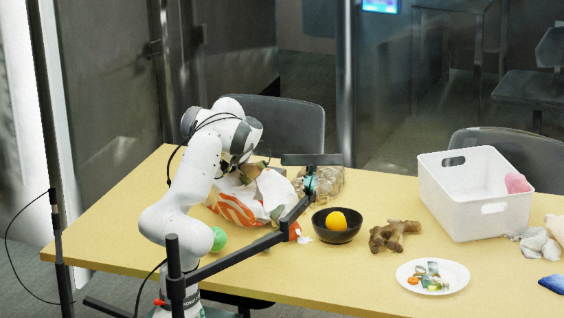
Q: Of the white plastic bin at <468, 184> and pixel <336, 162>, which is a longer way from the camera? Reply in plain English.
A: The white plastic bin at <468, 184> is further.
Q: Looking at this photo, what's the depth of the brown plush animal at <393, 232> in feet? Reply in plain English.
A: 12.0 feet from the camera.
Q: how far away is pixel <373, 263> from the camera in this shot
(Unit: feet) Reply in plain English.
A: About 11.7 feet.
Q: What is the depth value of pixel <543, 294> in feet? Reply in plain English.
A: Roughly 11.0 feet from the viewpoint.
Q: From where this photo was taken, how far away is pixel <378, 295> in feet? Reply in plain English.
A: Estimated at 11.1 feet.
